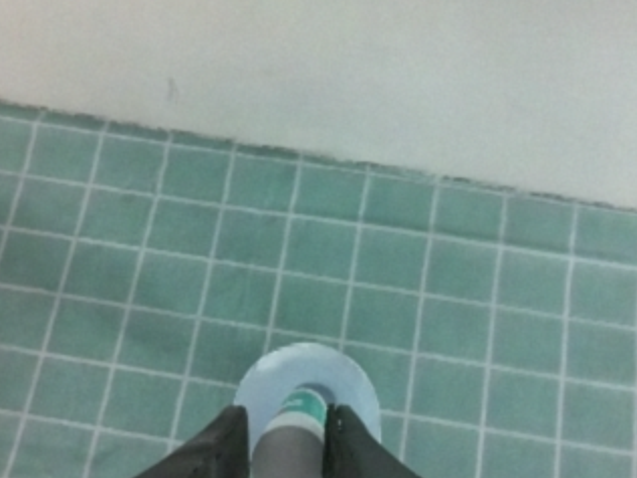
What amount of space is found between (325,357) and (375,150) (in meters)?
0.18

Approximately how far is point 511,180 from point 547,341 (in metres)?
0.11

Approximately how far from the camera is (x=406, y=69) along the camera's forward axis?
0.25m

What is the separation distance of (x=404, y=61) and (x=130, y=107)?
194 millimetres

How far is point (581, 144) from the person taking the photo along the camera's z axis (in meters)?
0.27

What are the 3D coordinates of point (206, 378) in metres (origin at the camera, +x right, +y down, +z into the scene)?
(-0.071, 0.091, 0.281)

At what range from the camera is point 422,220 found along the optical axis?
1.034 feet

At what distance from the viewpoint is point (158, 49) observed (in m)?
0.27

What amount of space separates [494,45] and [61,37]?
23.1 centimetres

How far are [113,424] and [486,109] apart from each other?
0.29 m

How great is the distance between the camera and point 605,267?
302mm

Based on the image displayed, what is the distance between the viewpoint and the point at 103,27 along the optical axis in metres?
0.26

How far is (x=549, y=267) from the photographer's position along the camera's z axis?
0.997 feet

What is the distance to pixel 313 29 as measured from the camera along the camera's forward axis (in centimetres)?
23.4

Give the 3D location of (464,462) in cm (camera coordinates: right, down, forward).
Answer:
(9.0, 13.9, 26.2)

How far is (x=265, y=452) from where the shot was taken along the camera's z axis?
10.5 cm

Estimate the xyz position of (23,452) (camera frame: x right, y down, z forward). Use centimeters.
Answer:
(-18.2, 13.4, 26.5)
